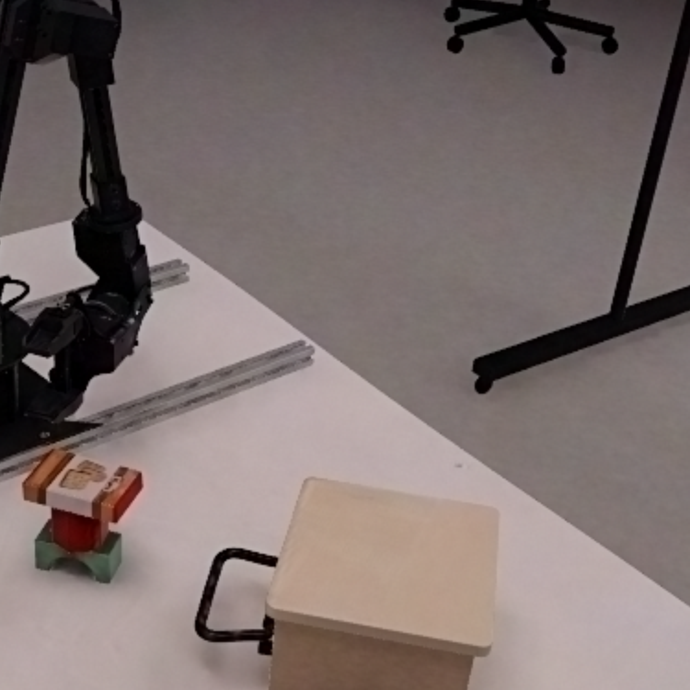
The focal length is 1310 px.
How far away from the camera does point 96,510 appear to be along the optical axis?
37.32 inches

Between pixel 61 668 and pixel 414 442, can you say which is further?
pixel 414 442

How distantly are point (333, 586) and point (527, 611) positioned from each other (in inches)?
8.76

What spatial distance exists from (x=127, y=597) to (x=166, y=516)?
0.105 m

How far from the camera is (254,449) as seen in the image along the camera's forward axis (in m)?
1.175

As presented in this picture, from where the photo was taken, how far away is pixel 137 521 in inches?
42.07

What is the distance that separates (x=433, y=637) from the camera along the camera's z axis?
832mm

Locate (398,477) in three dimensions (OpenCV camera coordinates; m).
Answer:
(0.048, 0.118, 1.161)

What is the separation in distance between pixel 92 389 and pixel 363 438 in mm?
261

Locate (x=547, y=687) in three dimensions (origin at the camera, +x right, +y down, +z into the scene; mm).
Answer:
(149, 251, 951)

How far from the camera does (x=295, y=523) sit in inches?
36.20

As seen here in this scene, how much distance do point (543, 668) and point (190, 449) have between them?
0.378 m

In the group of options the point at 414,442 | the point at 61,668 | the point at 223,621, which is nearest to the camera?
the point at 61,668

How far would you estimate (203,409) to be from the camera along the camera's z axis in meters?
1.223

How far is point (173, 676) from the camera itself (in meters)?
0.921

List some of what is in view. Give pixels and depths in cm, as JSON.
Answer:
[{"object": "black drawer handle", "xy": [265, 632], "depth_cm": 90.3}, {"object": "red hexagonal block", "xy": [74, 530], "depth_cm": 96.7}, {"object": "wooden drawer box", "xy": [409, 597], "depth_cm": 86.4}]

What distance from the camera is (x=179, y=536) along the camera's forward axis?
105.8cm
